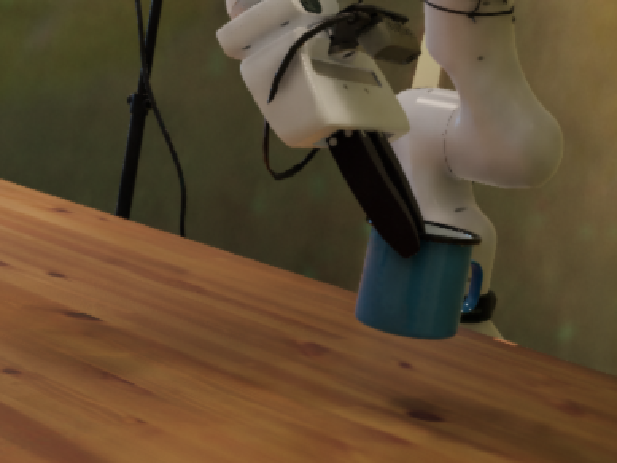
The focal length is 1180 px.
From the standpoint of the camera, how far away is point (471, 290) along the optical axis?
957 mm

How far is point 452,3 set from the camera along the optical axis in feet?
4.54

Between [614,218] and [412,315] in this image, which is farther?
[614,218]

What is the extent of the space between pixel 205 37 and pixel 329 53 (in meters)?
1.23

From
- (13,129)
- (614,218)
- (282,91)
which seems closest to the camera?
(282,91)

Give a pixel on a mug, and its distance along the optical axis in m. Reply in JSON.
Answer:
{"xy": [399, 298], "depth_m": 0.876}

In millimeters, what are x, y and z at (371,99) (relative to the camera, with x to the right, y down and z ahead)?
(48, -101, 900)

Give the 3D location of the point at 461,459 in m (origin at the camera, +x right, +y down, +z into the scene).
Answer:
(0.102, 0.150, 0.788)

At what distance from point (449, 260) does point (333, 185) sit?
1236 mm

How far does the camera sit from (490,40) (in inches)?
54.96

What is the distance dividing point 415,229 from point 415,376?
175mm

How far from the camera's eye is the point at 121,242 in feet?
4.53

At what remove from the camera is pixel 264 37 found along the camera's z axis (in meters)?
0.82

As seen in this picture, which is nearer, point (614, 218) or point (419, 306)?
point (419, 306)

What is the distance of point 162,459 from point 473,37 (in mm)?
823

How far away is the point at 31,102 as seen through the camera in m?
2.07

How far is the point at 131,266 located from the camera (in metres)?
1.25

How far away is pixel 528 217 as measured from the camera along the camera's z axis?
6.389 ft
